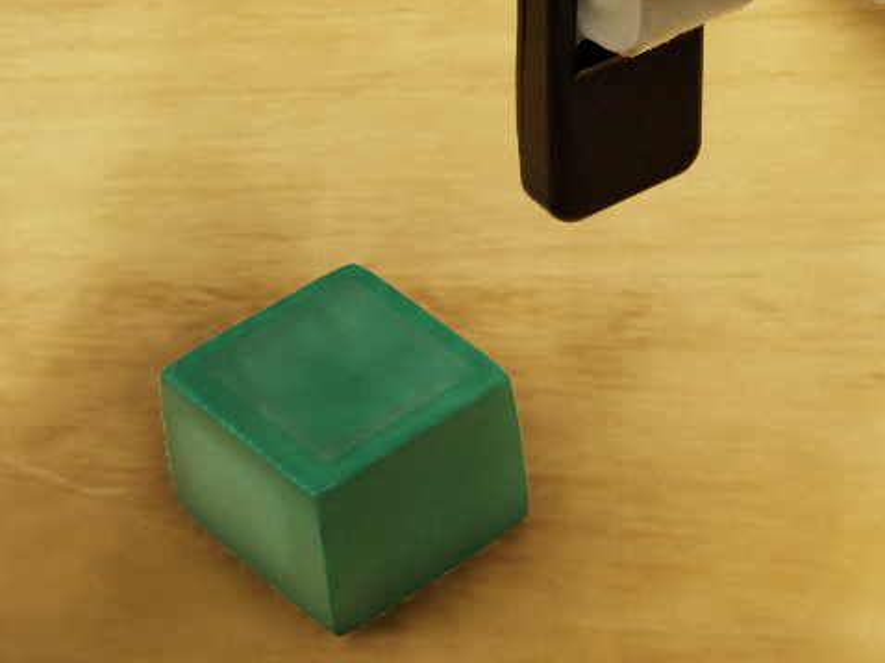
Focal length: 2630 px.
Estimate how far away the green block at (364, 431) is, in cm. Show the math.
Real size ≈ 4.4 cm
Endpoints: (208, 533), (484, 354)
Size in pixels = √((484 − 208)² + (533 − 354)²) = 329 px
Depth = focal length × real size / size in pixels = 2630 × 4.4 / 329 = 35.2 cm
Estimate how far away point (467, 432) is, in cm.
33.1
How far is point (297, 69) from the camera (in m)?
0.43
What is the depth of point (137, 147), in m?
0.42
